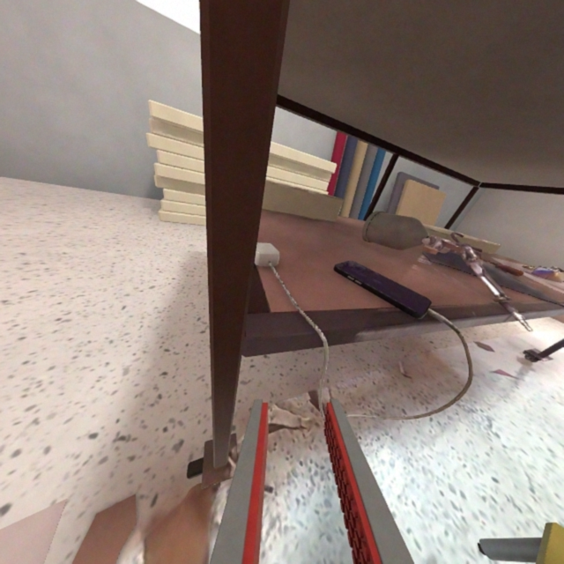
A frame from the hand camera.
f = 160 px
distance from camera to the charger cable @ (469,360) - 21.2 cm
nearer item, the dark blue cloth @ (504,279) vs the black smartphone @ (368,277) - the black smartphone
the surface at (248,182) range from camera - 7.9 cm
